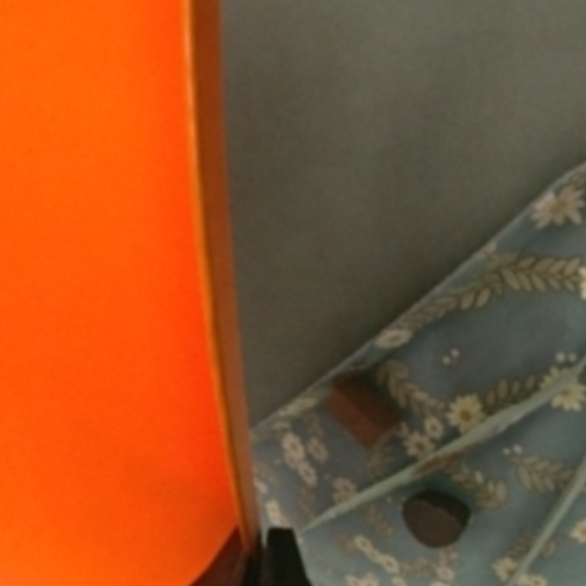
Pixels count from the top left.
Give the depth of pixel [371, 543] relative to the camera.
approx. 10.8 inches
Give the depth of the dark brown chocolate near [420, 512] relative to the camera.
approx. 8.4 inches
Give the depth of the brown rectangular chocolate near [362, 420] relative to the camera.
approx. 8.8 inches
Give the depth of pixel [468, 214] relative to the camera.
approx. 6.9 inches
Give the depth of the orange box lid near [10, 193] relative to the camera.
approx. 2.9 inches
